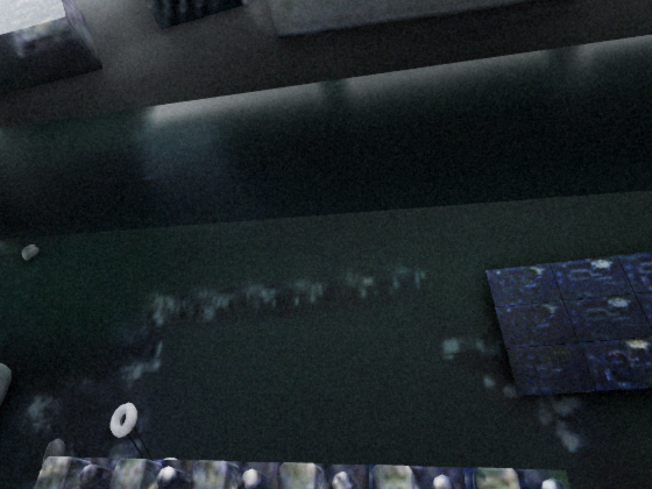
Is pixel column 438, row 431 less than 20 in from the camera?
Yes.
If I'm looking through this camera, how far away is pixel column 508, row 307? (Unit: inches) Digits only.
10.6
What's the distance from my viewpoint to pixel column 304, row 461? (Unit: inches) Digits only.
10.2
What is the distance between the camera and pixel column 529, row 172? (Unit: inches) Digits only.
13.4
